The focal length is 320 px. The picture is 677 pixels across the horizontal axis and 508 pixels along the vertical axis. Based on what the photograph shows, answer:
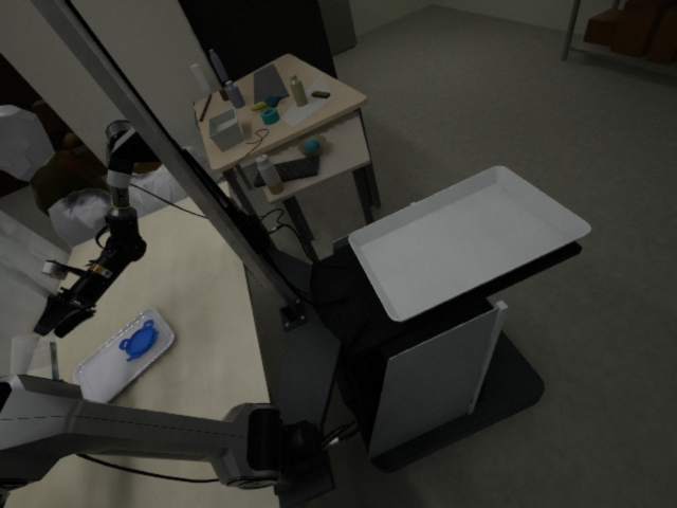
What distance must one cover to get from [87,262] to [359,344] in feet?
3.761

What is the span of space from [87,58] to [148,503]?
749mm

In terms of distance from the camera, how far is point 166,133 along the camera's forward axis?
1.402ft

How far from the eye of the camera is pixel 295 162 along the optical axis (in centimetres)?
142.3

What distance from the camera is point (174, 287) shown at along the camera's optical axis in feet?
3.307

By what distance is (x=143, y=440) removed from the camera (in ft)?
1.132

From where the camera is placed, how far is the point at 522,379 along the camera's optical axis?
112.7 cm

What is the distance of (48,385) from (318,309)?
20.19 inches

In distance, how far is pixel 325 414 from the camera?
0.609 metres

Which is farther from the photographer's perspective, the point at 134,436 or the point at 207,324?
the point at 207,324

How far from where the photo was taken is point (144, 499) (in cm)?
62.8

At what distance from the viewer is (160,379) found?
0.798 metres

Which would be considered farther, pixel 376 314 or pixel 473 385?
pixel 473 385

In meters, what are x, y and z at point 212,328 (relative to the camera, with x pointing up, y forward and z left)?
(-0.199, 0.861, 0.338)

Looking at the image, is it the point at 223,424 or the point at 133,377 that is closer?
the point at 223,424

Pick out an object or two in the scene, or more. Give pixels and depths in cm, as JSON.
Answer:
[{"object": "white tray", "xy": [108, 381], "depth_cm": 83.2}, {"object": "blue lid", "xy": [144, 342], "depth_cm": 88.2}, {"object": "keyboard", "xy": [295, 169], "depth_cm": 138.2}]

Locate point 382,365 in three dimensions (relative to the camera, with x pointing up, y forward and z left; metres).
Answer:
(-0.316, 0.911, -0.124)

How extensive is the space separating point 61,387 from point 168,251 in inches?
34.06
